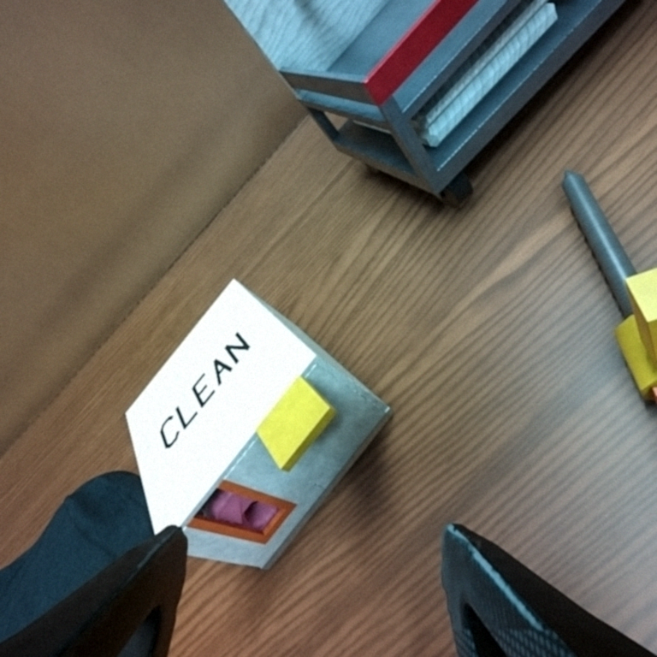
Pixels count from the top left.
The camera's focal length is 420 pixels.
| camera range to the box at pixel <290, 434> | 165 millimeters |
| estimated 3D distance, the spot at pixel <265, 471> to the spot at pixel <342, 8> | 302 millimeters |
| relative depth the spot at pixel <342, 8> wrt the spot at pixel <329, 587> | 92 millimeters |
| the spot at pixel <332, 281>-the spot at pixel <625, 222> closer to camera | the spot at pixel <625, 222> |
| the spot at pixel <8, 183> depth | 423 millimeters |
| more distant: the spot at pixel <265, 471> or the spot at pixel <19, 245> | the spot at pixel <19, 245> |
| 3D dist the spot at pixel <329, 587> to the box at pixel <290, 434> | 87 millimeters |
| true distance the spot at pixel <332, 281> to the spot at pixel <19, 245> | 368 millimeters |
